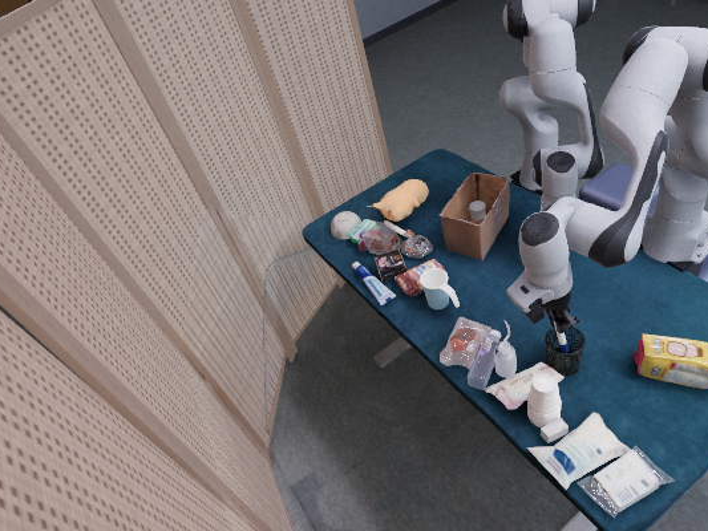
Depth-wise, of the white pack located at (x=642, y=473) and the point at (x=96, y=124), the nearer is the white pack located at (x=642, y=473).
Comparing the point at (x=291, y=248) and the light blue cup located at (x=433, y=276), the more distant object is the point at (x=291, y=248).
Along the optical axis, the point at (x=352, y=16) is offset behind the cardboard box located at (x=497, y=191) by 0.4 m.
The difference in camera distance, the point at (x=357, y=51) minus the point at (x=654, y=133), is 1.3 m.
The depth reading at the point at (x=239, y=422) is 1.9 m.
